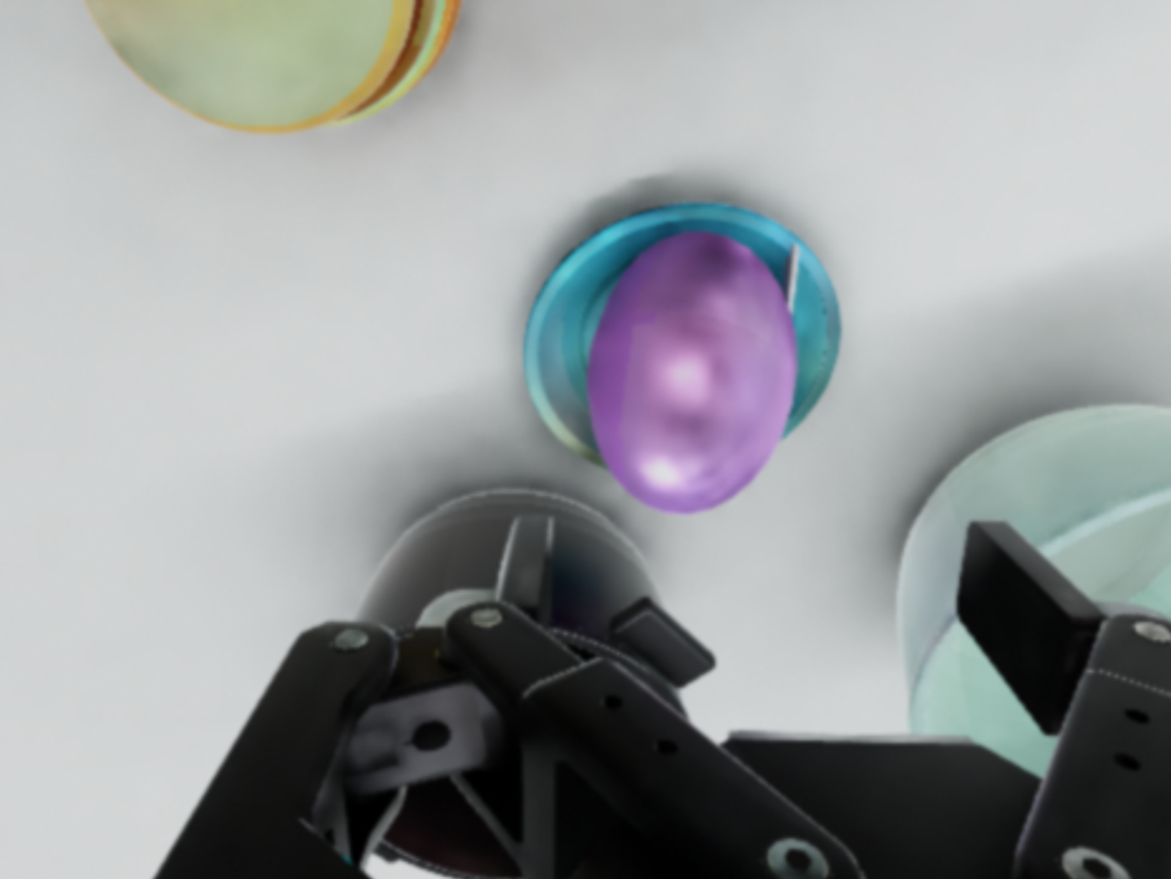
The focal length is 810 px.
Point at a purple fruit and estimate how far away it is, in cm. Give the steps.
Location: (671, 338)
Opposite edges: (692, 231), (692, 513)
Span in pixels = 513 - 231 = 282 px
Real span ≈ 7.7 cm
Depth = focal length × real span / span in pixels = 810 × 7.7 / 282 = 22.1 cm
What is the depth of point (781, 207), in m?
0.243
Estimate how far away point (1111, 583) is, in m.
0.325
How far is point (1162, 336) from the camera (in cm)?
27.2
